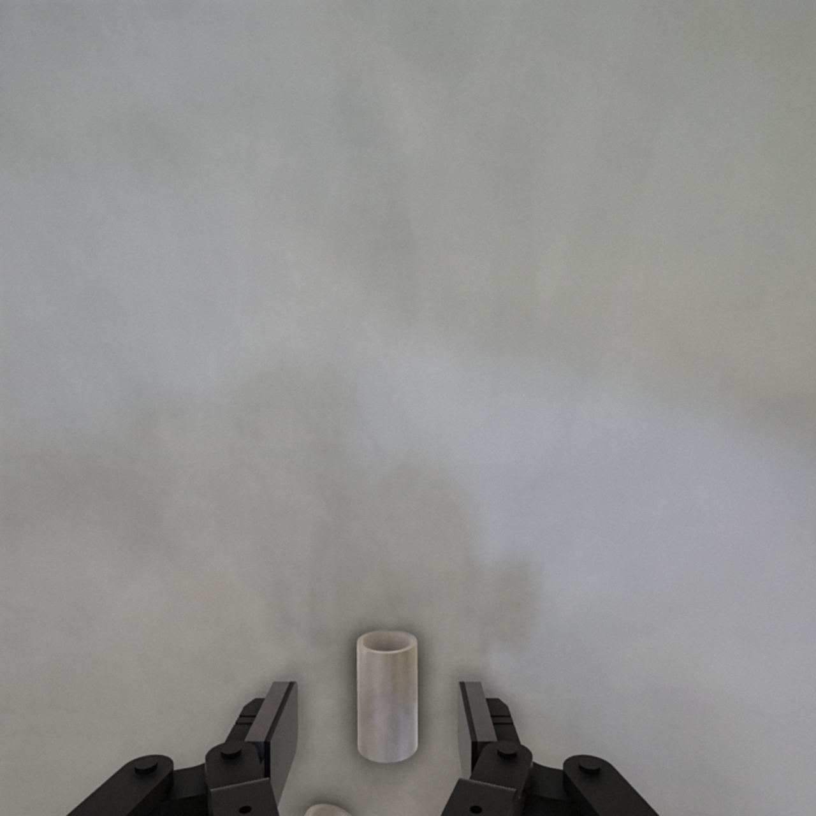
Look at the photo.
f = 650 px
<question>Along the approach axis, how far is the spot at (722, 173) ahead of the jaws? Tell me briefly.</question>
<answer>Still 1.7 cm.</answer>
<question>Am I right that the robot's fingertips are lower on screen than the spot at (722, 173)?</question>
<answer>Yes.</answer>
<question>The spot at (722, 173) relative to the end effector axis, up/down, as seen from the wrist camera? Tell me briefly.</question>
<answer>16.8 cm up in the wrist view.</answer>
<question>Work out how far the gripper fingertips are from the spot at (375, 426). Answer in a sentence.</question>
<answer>The fingertips are 8.9 cm from the spot at (375, 426).</answer>
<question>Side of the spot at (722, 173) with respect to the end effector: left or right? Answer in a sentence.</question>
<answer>For the spot at (722, 173), it's right.</answer>
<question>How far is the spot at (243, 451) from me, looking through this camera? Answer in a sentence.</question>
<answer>The spot at (243, 451) sits about 21.6 cm away.</answer>
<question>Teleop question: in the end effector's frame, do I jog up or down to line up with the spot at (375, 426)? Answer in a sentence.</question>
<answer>In the tool frame, pointing straight at the spot at (375, 426) requires the gripper to move up.</answer>
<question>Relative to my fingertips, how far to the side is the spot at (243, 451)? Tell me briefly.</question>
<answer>Just about 4.5 cm left.</answer>
